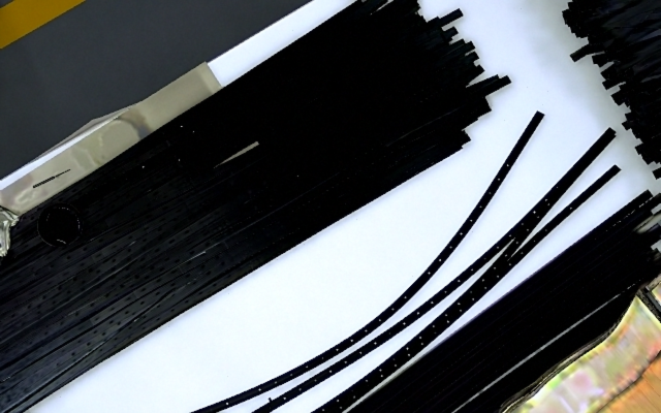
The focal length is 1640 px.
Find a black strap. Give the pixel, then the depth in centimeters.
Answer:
(340, 396), 234.0 centimeters

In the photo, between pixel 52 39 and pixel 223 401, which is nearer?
pixel 223 401

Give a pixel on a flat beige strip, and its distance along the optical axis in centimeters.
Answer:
[153,112], 244.0 centimeters

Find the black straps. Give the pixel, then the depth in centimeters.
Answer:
(238,198), 240.1 centimeters

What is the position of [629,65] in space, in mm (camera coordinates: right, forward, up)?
(433, 2373, 204)

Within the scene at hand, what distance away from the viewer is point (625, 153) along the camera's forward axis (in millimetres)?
2425

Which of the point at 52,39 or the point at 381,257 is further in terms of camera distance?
the point at 52,39

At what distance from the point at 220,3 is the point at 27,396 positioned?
3.950 ft

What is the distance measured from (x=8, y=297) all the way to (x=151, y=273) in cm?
20.9

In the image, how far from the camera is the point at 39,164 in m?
2.424

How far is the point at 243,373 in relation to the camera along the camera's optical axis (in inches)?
92.57

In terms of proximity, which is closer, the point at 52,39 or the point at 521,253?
the point at 521,253

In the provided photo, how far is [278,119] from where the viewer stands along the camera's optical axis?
242.8 cm

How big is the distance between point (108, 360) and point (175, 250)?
7.29 inches

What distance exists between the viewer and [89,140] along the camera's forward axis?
2.430 m

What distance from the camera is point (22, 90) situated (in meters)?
3.265

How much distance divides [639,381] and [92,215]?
0.819 meters

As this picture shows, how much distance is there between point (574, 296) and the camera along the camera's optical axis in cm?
236.9

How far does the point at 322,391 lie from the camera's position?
234.5cm

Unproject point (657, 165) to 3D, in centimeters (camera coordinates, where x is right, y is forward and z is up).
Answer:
(48.3, 242.0, 6.0)
